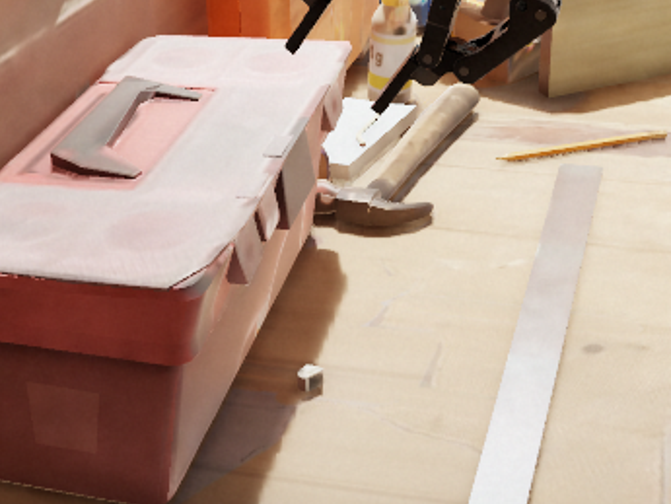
- If I'm looking through this camera, how far away is the red toolbox at <123, 359>?
- Roughly 62.4 centimeters
- depth from camera for the spot at pixel <629, 164>
- Roughly 103.0 centimeters
- which is deeper the spot at pixel <139, 370> or the spot at pixel <92, 135>
- The spot at pixel <92, 135>
- Is the spot at pixel <374, 197> farther from the camera than the spot at pixel <370, 413>?
- Yep
- I want to know how far the spot at pixel <257, 10> is from the camera.
- Roughly 99.2 centimeters
- Could you tell me how far apart the spot at pixel <139, 370> and the red toolbox at <123, 359> really are?
- Roughly 1.6 centimeters
- Find out if the spot at pixel <86, 275> is farther than 29 centimeters from the camera
- Yep
